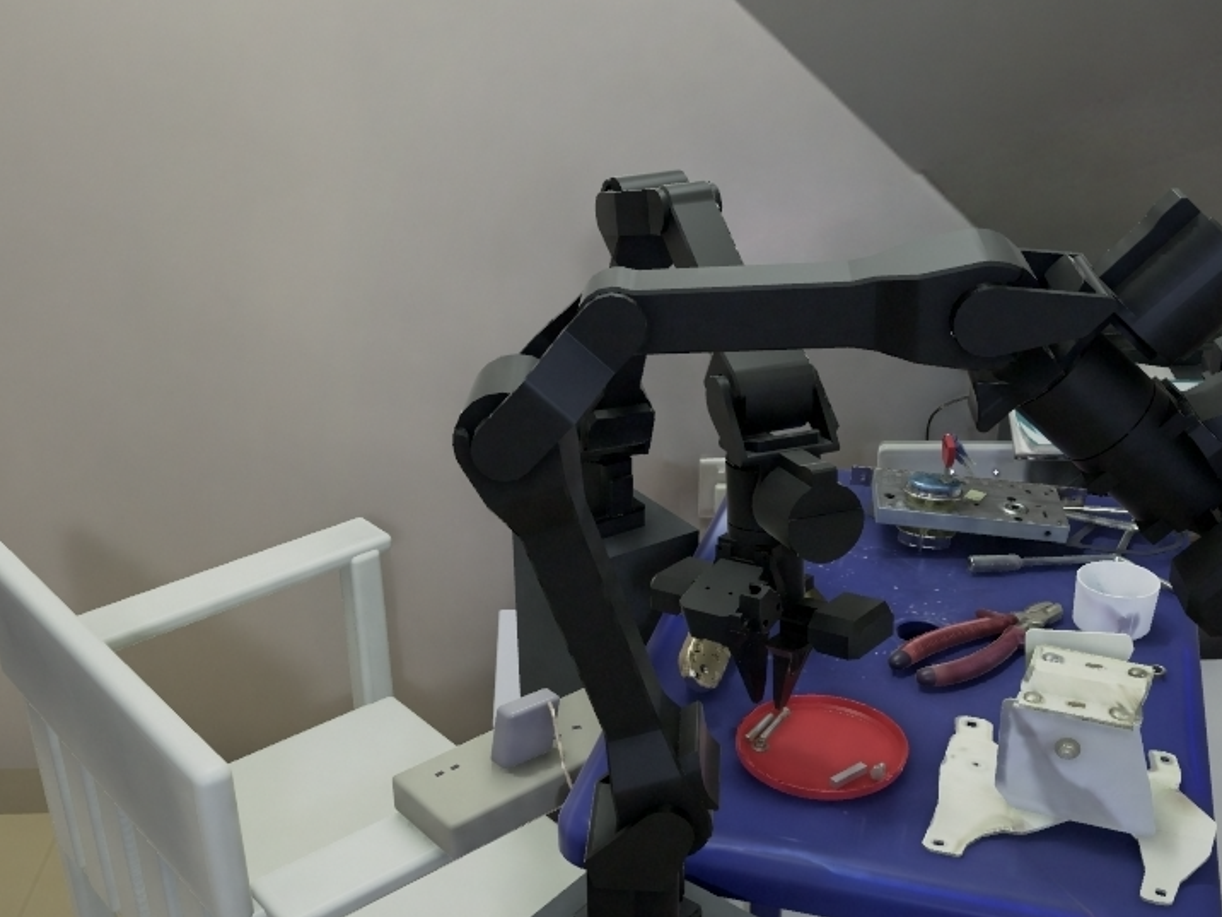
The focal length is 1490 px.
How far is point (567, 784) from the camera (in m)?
1.239
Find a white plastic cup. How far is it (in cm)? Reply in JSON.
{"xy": [1134, 595], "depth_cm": 131.6}
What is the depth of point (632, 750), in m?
0.885
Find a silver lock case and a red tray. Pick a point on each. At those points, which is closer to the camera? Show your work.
Silver lock case: at (929, 508), depth ≈ 141.5 cm
Red tray: at (833, 730), depth ≈ 118.0 cm
Comparison: 118.0 < 141.5
Answer: red tray
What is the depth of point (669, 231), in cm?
115.6
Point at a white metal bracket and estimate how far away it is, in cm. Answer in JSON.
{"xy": [1091, 694], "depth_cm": 101.7}
